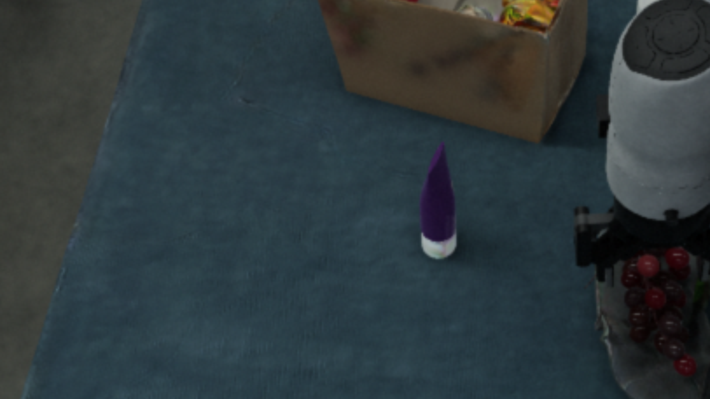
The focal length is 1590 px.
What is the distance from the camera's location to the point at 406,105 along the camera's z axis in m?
1.603

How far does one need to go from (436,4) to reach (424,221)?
9.95 inches

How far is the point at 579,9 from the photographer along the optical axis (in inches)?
60.92

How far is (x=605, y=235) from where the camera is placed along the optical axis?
4.327 ft

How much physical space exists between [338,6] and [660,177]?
0.471m

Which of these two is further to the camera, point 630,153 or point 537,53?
point 537,53

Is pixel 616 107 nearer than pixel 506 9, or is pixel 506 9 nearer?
pixel 616 107

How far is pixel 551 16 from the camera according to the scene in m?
1.516

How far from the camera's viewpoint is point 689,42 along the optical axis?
3.492ft

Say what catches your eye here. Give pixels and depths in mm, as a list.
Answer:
- grapes [658,291]: 1351 mm
- cardboard box [529,77]: 1495 mm

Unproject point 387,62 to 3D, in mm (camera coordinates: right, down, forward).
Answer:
(32, -134, 1559)

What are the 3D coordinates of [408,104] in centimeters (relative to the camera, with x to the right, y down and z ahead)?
(5.4, -9.6, 160.0)

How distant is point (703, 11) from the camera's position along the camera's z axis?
1.074m

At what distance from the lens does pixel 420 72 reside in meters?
1.552

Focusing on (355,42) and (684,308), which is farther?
(355,42)

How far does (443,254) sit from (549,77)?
198mm

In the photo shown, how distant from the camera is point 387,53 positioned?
1.548 m

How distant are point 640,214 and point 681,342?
18.2cm
